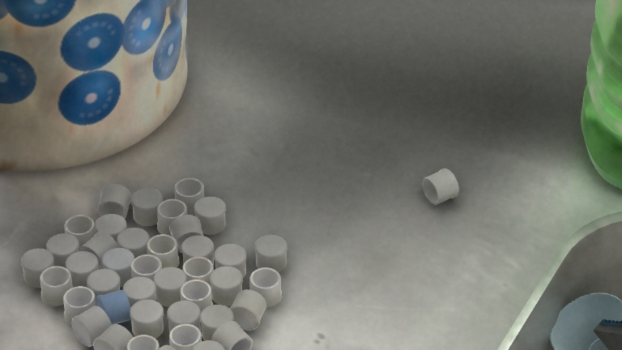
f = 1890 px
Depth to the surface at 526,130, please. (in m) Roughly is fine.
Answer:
I'd estimate 1.3 meters.
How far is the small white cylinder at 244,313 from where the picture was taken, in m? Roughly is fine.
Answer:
Depth: 1.2 meters.
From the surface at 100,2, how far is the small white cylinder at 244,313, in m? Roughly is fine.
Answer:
roughly 0.2 meters
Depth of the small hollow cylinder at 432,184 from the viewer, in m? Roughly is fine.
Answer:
Somewhere near 1.2 meters.
